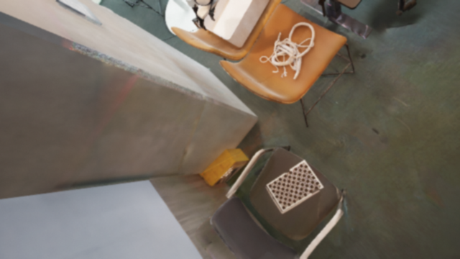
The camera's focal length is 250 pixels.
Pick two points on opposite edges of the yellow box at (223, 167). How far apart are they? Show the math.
Physical size ≈ 40.9 cm
Opposite edges: (208, 182), (242, 150)
Apparent size = √((242 − 208)² + (182 − 150)²) = 47 px
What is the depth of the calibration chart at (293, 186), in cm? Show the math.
Physical size ≈ 29.5 cm
Opposite edges: (275, 198), (314, 173)
Apparent size = √((314 − 275)² + (198 − 173)²) = 46 px
Distance from the camera = focal length × physical size ÷ apparent size = 250 × 29.5 ÷ 46 = 160.3 cm
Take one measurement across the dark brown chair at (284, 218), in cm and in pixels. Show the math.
Physical size ≈ 55.3 cm
Opposite edges: (235, 181), (318, 243)
Apparent size = √((318 − 235)² + (243 − 181)²) = 104 px
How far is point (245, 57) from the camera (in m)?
1.49
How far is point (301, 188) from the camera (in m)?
1.55
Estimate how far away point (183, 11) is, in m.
2.65
